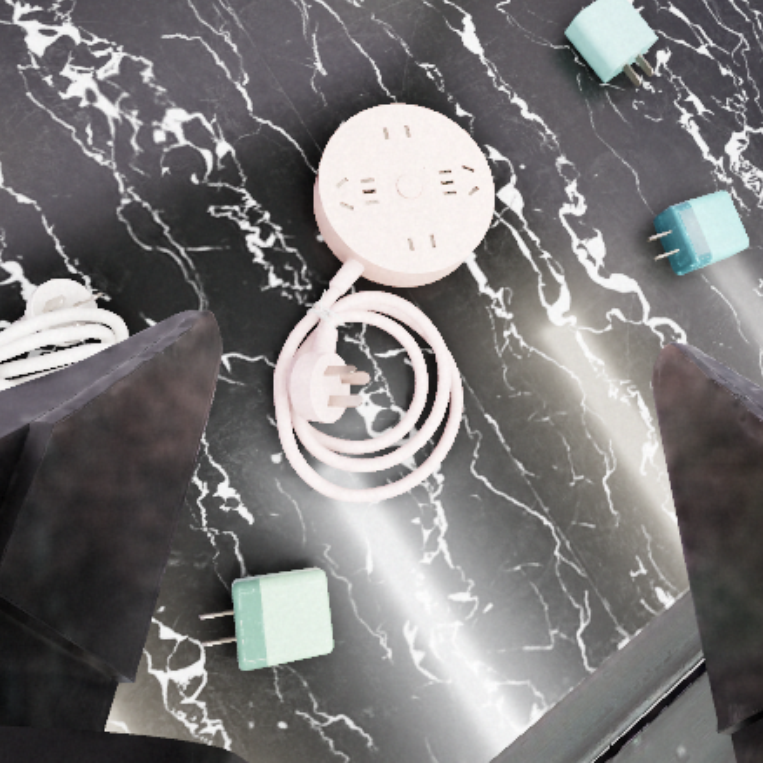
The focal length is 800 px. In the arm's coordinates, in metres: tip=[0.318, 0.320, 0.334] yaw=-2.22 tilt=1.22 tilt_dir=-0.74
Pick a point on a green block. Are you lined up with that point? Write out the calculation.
Green block: pixel (283, 617)
Spot straight below the gripper: (300, 450)
Offset right in the picture ~ -0.004 m
Offset up in the picture ~ -0.083 m
Picture right, in the arm's axes = (cos(yaw), sin(yaw)) = (cos(-2.22), sin(-2.22)) = (-0.605, -0.797)
Picture up, in the arm's axes = (-sin(yaw), cos(yaw)) = (0.797, -0.605)
Move = offset right * picture right + offset up * picture up = -0.004 * (-0.605, -0.797) + (-0.083) * (0.797, -0.605) = (-0.064, 0.053) m
Target = tip + move = (0.318, 0.320) + (-0.064, 0.053) = (0.254, 0.373) m
Distance to move = sqrt((-0.064)**2 + 0.053**2) = 0.083 m
Lined up (within 0.02 m)? 0.083 >= 0.02, so no
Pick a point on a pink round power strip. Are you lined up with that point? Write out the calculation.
Pink round power strip: pixel (411, 232)
Spot straight below the gripper: (300, 450)
Offset right in the picture ~ 0.048 m
Offset up in the picture ~ 0.120 m
Picture right, in the arm's axes = (cos(yaw), sin(yaw)) = (cos(-2.22), sin(-2.22)) = (-0.605, -0.797)
Picture up, in the arm's axes = (-sin(yaw), cos(yaw)) = (0.797, -0.605)
Move = offset right * picture right + offset up * picture up = 0.048 * (-0.605, -0.797) + 0.120 * (0.797, -0.605) = (0.067, -0.111) m
Target = tip + move = (0.318, 0.320) + (0.067, -0.111) = (0.385, 0.209) m
Distance to move = sqrt(0.067**2 + (-0.111)**2) = 0.130 m
Lined up (within 0.02 m)? 0.130 >= 0.02, so no
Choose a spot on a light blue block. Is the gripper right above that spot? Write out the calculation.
Light blue block: pixel (695, 220)
Spot straight below the gripper: (300, 450)
Offset right in the picture ~ 0.228 m
Offset up in the picture ~ 0.155 m
Picture right, in the arm's axes = (cos(yaw), sin(yaw)) = (cos(-2.22), sin(-2.22)) = (-0.605, -0.797)
Picture up, in the arm's axes = (-sin(yaw), cos(yaw)) = (0.797, -0.605)
Move = offset right * picture right + offset up * picture up = 0.228 * (-0.605, -0.797) + 0.155 * (0.797, -0.605) = (-0.014, -0.275) m
Target = tip + move = (0.318, 0.320) + (-0.014, -0.275) = (0.304, 0.045) m
Distance to move = sqrt((-0.014)**2 + (-0.275)**2) = 0.275 m
Lined up (within 0.02 m)? 0.275 >= 0.02, so no
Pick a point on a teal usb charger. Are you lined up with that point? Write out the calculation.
Teal usb charger: pixel (614, 25)
Spot straight below the gripper: (300, 450)
Offset right in the picture ~ 0.172 m
Offset up in the picture ~ 0.278 m
Picture right, in the arm's axes = (cos(yaw), sin(yaw)) = (cos(-2.22), sin(-2.22)) = (-0.605, -0.797)
Picture up, in the arm's axes = (-sin(yaw), cos(yaw)) = (0.797, -0.605)
Move = offset right * picture right + offset up * picture up = 0.172 * (-0.605, -0.797) + 0.278 * (0.797, -0.605) = (0.118, -0.305) m
Target = tip + move = (0.318, 0.320) + (0.118, -0.305) = (0.436, 0.015) m
Distance to move = sqrt(0.118**2 + (-0.305)**2) = 0.327 m
Lined up (within 0.02 m)? 0.327 >= 0.02, so no
